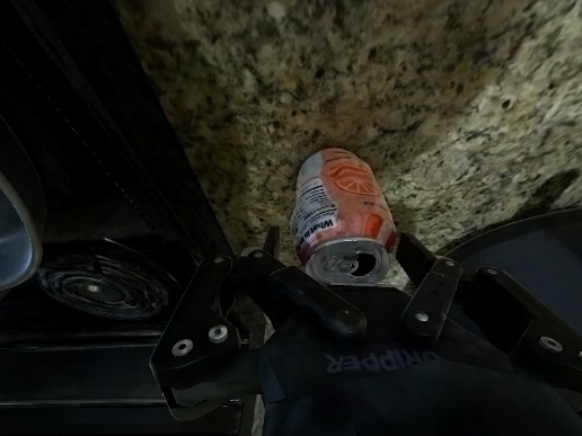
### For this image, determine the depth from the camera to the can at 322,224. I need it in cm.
About 12.8 cm.

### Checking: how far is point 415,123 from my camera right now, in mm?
About 191 mm.

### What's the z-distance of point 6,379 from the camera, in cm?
About 37.0 cm.

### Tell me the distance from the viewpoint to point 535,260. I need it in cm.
About 19.4 cm.

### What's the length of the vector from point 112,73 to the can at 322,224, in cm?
About 16.6 cm.

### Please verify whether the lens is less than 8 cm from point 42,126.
No.

